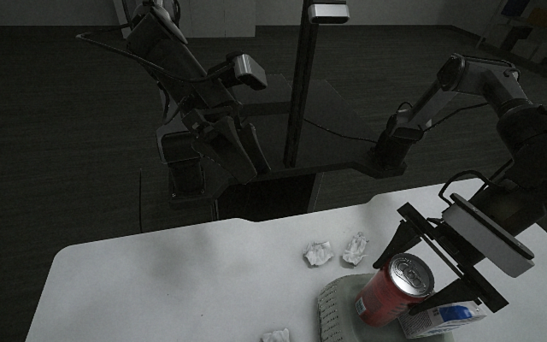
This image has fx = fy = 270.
### The red soda can at (396, 280) or the point at (22, 286): which one is farther away from the camera?
The point at (22, 286).

### How far back from the lens is the crumpled white tissue at (320, 251)?
About 61.0 cm.

### Tell me how far into the scene the point at (293, 333) sits, measured from the camera.
About 50.1 cm.

### How far does the camera sit from the point at (80, 182)?
About 172.8 cm.

